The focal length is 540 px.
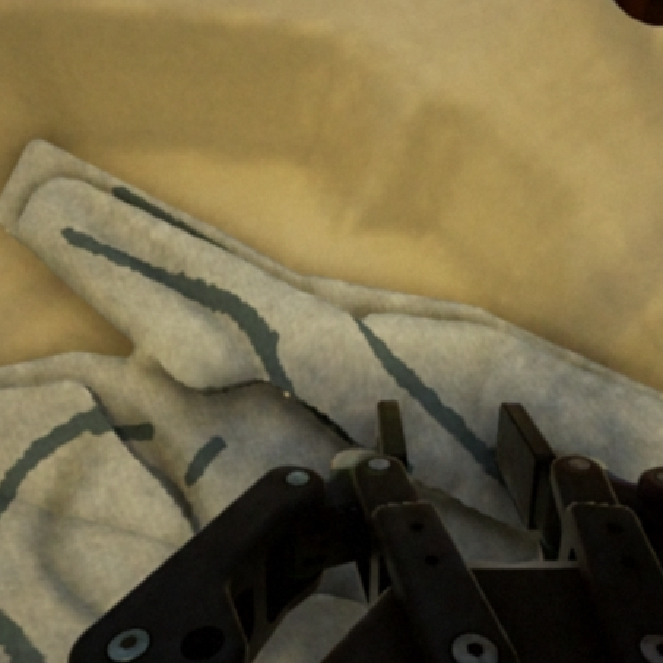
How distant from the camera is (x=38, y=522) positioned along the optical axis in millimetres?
173

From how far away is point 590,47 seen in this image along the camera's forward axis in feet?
0.740

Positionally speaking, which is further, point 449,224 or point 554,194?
point 449,224

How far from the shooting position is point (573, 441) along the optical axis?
17.5 centimetres

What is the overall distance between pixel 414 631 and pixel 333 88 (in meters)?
0.219

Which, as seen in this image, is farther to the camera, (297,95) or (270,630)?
(297,95)

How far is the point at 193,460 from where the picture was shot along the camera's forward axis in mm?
185

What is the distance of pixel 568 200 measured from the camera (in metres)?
0.212

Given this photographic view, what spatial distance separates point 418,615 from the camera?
7.3cm

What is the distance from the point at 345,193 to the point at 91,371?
125 millimetres

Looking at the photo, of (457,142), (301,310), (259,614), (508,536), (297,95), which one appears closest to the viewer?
(259,614)

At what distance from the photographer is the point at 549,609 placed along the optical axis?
3.20 inches

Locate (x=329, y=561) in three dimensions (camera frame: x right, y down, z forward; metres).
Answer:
(0.000, 0.051, 0.118)

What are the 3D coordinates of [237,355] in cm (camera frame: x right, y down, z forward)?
(-3.2, 0.9, 19.1)

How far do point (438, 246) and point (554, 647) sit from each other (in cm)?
18.6

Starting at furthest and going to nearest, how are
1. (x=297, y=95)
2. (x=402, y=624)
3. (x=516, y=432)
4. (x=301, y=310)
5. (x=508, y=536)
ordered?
1. (x=297, y=95)
2. (x=301, y=310)
3. (x=508, y=536)
4. (x=516, y=432)
5. (x=402, y=624)

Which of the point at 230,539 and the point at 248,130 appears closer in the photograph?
the point at 230,539

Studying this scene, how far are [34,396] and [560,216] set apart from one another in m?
0.203

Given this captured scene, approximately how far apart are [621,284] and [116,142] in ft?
0.716

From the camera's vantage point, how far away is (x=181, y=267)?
0.205 m

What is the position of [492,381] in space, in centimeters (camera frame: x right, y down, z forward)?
(5.9, 1.8, 19.2)

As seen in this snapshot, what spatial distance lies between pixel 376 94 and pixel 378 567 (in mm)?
193

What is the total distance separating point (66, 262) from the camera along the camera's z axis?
0.201 meters
